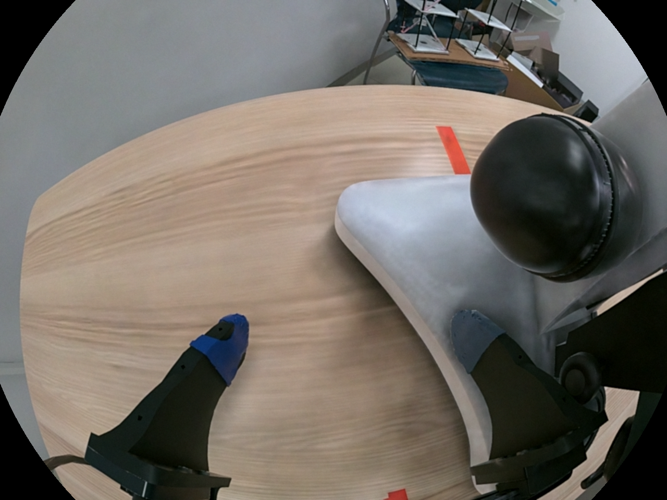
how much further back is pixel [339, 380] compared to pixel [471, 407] 4.5 cm.
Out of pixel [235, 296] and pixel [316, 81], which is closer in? Pixel [235, 296].
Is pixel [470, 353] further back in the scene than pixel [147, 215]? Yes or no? No.
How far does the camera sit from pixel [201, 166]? 19.8 cm.
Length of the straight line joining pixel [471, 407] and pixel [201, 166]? 28.0 cm.
